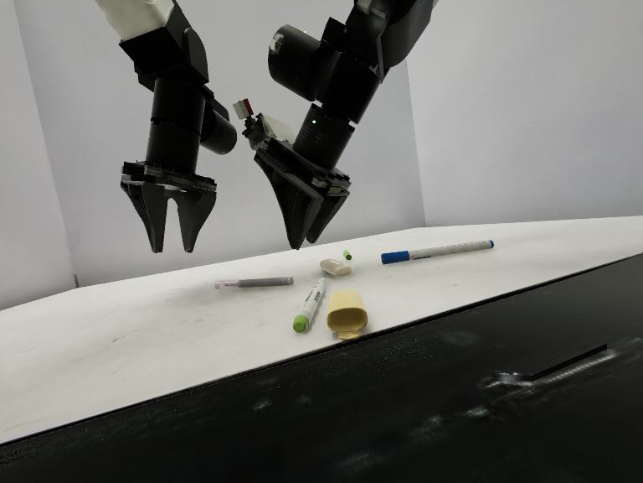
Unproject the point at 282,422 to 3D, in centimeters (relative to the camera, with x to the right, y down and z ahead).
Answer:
(-1.4, 6.3, 8.6)

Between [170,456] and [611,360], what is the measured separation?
0.158 metres

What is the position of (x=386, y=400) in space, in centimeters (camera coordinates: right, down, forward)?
(2.4, 5.8, 8.9)

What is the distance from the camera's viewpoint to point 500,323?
0.433 ft

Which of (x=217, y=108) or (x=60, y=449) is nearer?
(x=60, y=449)

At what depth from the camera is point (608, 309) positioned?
0.127m

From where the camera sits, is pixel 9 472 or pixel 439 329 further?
pixel 439 329

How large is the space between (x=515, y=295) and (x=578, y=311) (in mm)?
36

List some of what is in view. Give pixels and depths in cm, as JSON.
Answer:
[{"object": "highlighter pen", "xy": [335, 266], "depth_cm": 30.4}, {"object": "grey pen", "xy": [241, 284], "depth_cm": 31.9}, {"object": "yellow pen cap", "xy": [351, 319], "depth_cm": 15.5}, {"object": "white pen", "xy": [412, 255], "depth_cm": 32.8}]

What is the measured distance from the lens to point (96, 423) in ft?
0.327

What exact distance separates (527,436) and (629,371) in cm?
5.3

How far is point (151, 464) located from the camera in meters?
0.076

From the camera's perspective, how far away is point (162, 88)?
11.56 inches

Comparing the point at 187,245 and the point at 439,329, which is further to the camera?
the point at 187,245

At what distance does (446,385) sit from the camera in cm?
9.2

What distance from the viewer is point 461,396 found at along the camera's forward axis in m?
0.085

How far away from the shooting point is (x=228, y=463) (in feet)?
0.238

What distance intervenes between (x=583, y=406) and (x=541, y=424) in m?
0.017
